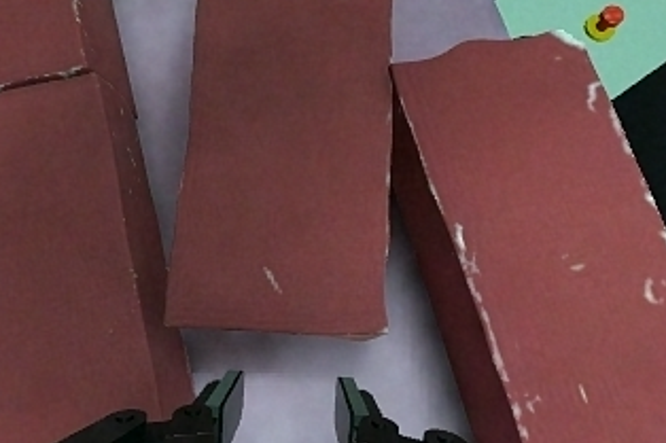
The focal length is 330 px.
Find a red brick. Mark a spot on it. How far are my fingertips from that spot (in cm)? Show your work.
Where the fingertips would meet: pixel (288, 401), depth ≈ 14.3 cm
Red brick: pixel (272, 66), depth ≈ 19.2 cm
Forward = object depth − fingertip depth = 19.2 − 14.3 = 4.9 cm
Right of the fingertips ≈ -1.1 cm
Down from the fingertips ≈ -17.4 cm
Distance = √(forward² + right² + down²) = √(4.9² + (-1.1)² + (-17.4)²) = 18.1 cm
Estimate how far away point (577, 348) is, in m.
0.164
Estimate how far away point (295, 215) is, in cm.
17.8
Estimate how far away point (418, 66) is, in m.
0.189
